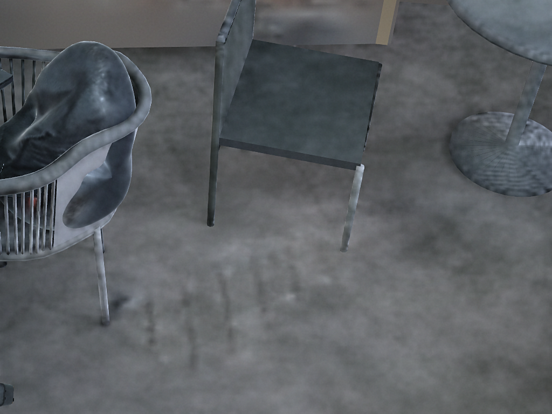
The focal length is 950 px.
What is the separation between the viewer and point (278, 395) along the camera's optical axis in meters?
2.737

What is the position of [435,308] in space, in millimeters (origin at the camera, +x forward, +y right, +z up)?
(3020, 511, -325)

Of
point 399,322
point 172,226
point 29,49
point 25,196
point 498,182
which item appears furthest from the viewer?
point 498,182

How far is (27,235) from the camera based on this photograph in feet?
8.185

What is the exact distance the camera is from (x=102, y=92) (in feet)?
7.459

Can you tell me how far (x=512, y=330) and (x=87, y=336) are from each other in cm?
132.2

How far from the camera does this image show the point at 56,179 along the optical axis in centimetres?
228.9

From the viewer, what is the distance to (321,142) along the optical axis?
294.4 centimetres

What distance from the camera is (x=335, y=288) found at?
3043 millimetres

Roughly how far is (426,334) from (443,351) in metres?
0.079

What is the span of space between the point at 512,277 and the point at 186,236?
1.093 m

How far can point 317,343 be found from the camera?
2882 millimetres

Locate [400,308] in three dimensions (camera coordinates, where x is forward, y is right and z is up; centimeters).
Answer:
(300.7, 39.5, -32.3)

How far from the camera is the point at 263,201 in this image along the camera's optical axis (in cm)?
329.4

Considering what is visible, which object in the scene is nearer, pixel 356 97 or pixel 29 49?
pixel 29 49

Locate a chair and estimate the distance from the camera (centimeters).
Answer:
(19, 236), 248.9 centimeters

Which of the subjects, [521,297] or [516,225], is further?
[516,225]

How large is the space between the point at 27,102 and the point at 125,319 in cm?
76.8
